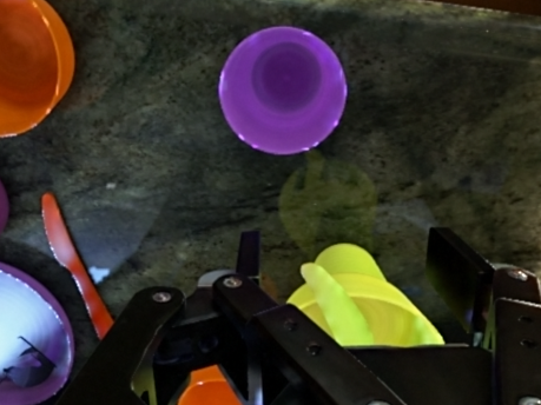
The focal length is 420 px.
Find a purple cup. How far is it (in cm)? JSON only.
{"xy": [297, 103], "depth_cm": 33.9}
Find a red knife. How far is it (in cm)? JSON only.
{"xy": [64, 240], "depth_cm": 39.8}
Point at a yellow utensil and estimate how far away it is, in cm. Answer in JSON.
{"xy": [357, 333], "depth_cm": 25.4}
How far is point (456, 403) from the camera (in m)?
0.078
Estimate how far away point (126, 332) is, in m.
0.096
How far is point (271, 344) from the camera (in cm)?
8.6
